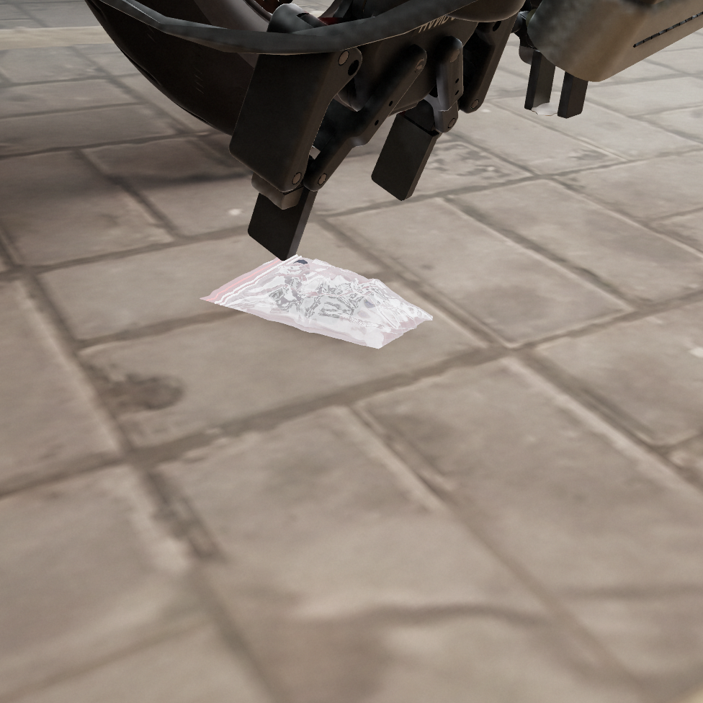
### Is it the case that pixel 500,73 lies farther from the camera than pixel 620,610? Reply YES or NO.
YES

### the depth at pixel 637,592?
32.4 cm

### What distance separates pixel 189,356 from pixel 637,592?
23.9 cm

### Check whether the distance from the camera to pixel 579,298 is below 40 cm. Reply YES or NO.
NO

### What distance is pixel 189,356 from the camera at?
44.8 cm

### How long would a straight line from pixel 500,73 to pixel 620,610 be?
77.9 cm

